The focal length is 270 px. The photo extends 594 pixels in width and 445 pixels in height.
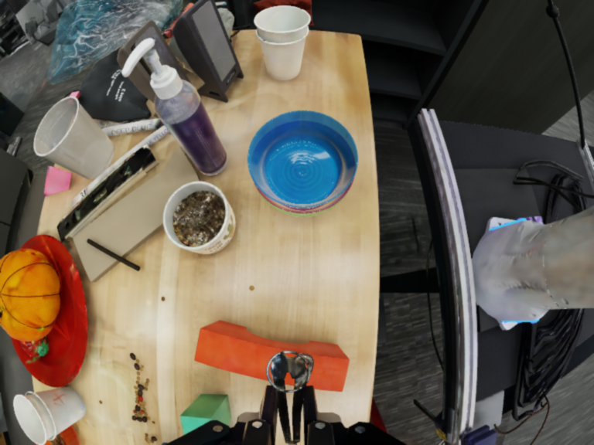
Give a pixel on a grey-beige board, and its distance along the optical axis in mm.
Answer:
(143, 222), 329 mm

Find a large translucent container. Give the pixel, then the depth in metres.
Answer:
(88,150), 0.300 metres

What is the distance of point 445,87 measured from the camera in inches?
42.77

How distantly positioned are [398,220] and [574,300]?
3.993 ft

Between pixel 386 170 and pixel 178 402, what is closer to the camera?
pixel 178 402

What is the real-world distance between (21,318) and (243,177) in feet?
1.246

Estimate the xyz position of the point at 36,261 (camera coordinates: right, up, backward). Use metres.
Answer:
(-0.375, -0.056, -0.256)

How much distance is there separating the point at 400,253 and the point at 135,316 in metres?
1.253

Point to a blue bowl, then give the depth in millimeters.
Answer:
(287,148), 329 millimeters

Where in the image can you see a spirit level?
(123, 180)

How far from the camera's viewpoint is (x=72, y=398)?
0.808 ft

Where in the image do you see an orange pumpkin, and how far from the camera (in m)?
(25, 311), 0.209 m

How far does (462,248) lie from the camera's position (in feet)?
1.132

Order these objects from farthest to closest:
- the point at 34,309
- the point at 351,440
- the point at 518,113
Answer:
the point at 518,113, the point at 34,309, the point at 351,440

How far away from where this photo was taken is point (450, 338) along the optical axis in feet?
1.149

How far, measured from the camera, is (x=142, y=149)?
1.155 feet

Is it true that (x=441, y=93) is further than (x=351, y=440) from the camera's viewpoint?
Yes

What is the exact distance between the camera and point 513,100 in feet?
3.329

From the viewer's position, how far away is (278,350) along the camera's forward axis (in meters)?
0.235

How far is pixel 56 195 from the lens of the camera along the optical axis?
351 mm

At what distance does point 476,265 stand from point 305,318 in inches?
10.24

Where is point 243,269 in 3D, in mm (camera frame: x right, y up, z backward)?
(-67, -58, -328)
